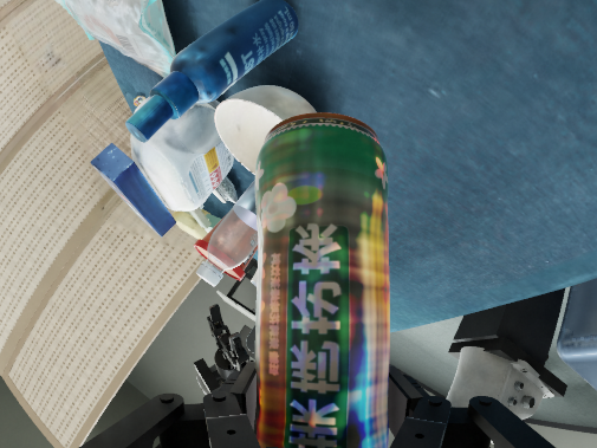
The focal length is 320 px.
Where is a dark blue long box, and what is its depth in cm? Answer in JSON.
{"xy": [110, 161], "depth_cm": 28.8}
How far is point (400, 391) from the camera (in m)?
0.115
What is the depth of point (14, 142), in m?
0.770
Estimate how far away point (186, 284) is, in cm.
92.9
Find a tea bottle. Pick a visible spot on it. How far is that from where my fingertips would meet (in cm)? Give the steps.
Where the fingertips would meet: at (321, 384), depth ≈ 14.6 cm
Tea bottle: at (331, 286), depth ≈ 11.2 cm
Ahead = object depth − fingertip depth = 11.2 − 14.6 = -3.4 cm
Right of the fingertips ≈ 0.2 cm
Down from the fingertips ≈ -4.8 cm
Straight-line distance = √(ahead² + right² + down²) = √((-3.4)² + 0.2² + (-4.8)²) = 5.9 cm
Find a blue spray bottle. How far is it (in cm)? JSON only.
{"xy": [194, 80], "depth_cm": 16.1}
